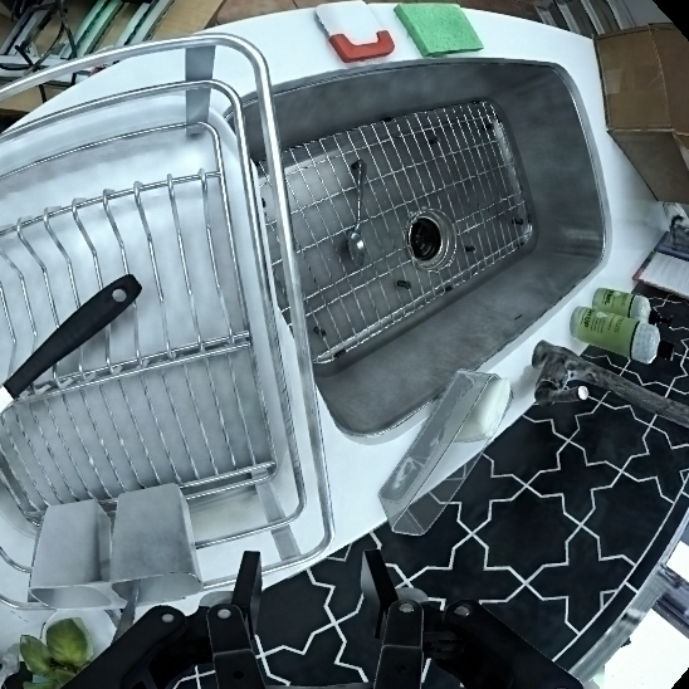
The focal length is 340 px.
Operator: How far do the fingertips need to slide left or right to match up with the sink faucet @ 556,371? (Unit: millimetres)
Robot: Roughly 360 millimetres right for the sink faucet @ 556,371.
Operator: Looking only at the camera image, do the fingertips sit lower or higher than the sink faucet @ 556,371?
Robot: The fingertips are lower in the camera image.
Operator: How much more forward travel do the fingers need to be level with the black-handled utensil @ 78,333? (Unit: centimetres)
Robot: Close to 8.0 centimetres.
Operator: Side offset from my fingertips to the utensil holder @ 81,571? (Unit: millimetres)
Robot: About 175 millimetres left.
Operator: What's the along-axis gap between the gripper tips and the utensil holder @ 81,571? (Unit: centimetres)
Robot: 5.3 centimetres ahead.
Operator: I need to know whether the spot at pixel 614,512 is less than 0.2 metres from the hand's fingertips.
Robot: No
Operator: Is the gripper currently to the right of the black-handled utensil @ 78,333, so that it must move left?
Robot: Yes
